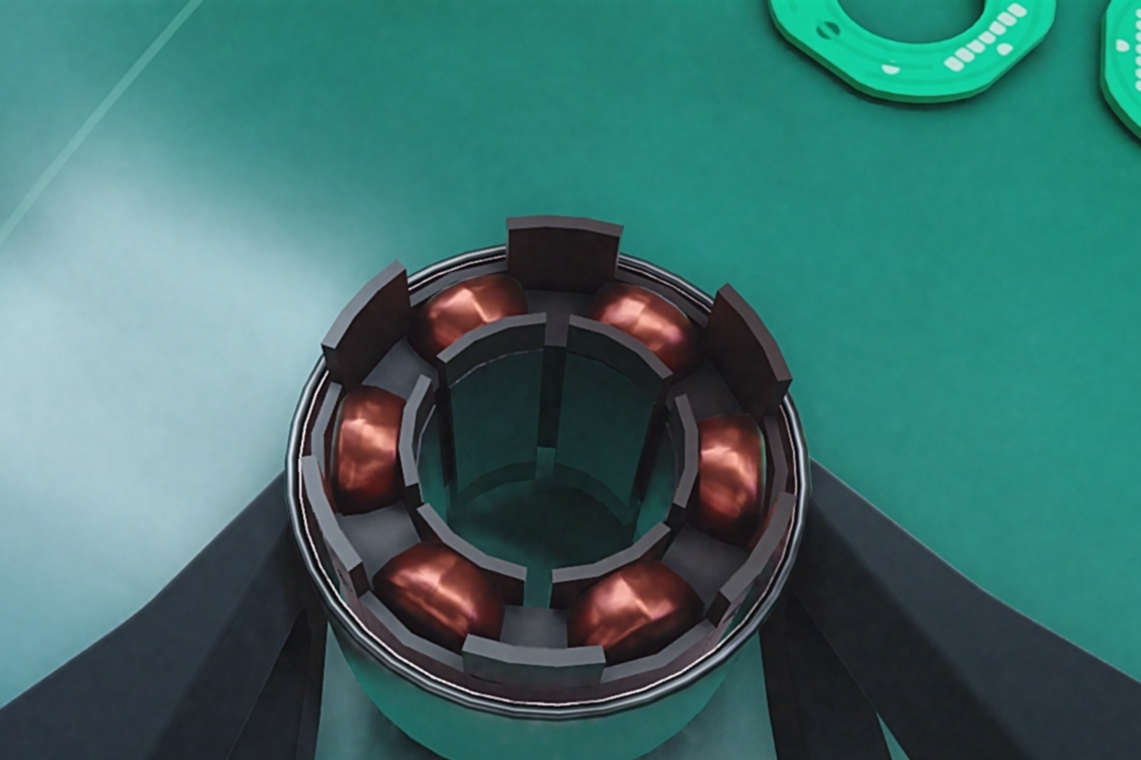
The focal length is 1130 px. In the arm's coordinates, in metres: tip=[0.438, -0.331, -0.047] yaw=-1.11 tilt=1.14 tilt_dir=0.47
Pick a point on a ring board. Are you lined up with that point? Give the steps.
Ring board: at (986, 53)
Spot straight below the gripper: (534, 572)
Gap right in the image ≈ 0.068 m
Gap up in the image ≈ 0.080 m
Image right, in the arm's axes = (cos(yaw), sin(yaw)) = (cos(-1.11), sin(-1.11)) = (0.445, -0.896)
Image up, in the arm's axes = (-sin(yaw), cos(yaw)) = (0.896, 0.445)
Move = gap right · image right + gap up · image up = 0.068 · (0.445, -0.896) + 0.080 · (0.896, 0.445) = (0.102, -0.025) m
Goal = tip + move = (0.438, -0.331) + (0.102, -0.025) = (0.540, -0.356) m
Distance to move = √(0.102² + (-0.025)²) = 0.105 m
Lined up (within 0.02 m)? 0.105 ≥ 0.02, so no
